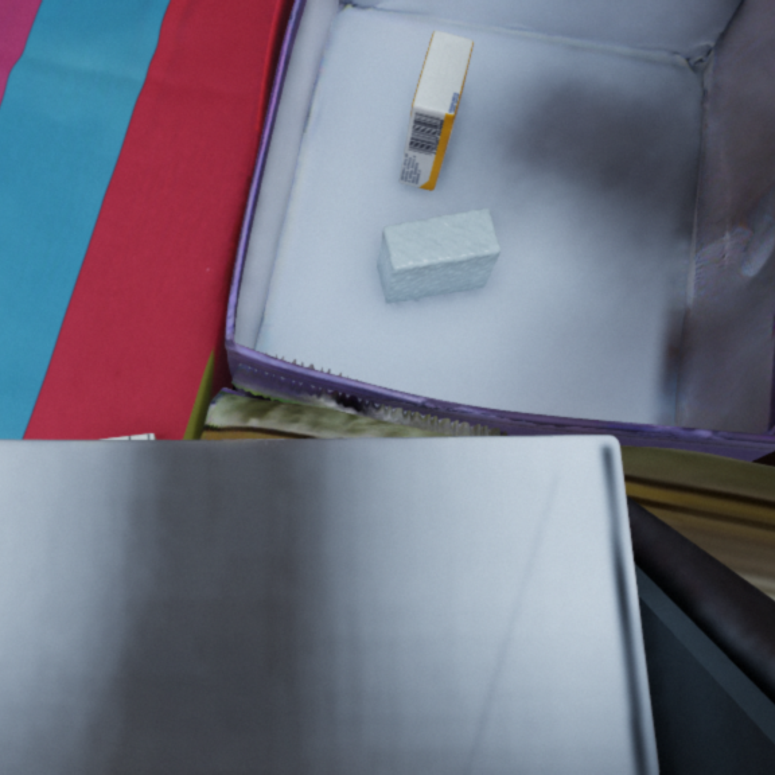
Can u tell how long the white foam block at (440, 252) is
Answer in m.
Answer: It measures roughly 0.070m.
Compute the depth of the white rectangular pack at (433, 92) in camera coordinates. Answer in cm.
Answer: It's 47.2cm away.
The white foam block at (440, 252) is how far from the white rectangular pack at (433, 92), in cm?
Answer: Best guess: 8.3cm.
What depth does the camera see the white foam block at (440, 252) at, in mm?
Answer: Close to 473mm.
